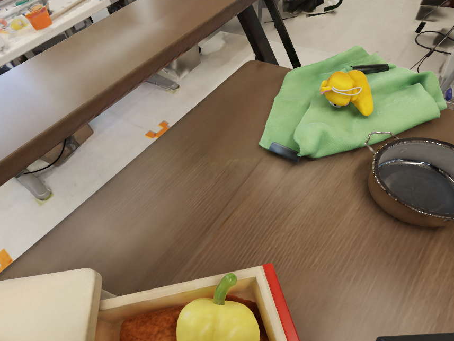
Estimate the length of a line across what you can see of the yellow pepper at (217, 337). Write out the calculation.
Actual size ~ 4.2 cm
Opposite edges: (176, 337), (259, 339)
Size in the image = sqrt((259 - 176)**2 + (339 - 337)**2) = 83 px
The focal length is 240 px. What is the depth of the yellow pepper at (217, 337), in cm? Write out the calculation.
Depth = focal length * actual size / size in the image = 240 * 4.2 / 83 = 12.1 cm
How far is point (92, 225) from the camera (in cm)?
29.2
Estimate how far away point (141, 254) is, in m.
0.262
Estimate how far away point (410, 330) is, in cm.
19.1
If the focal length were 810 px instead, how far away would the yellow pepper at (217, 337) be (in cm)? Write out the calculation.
Depth = focal length * actual size / size in the image = 810 * 4.2 / 83 = 41.0 cm
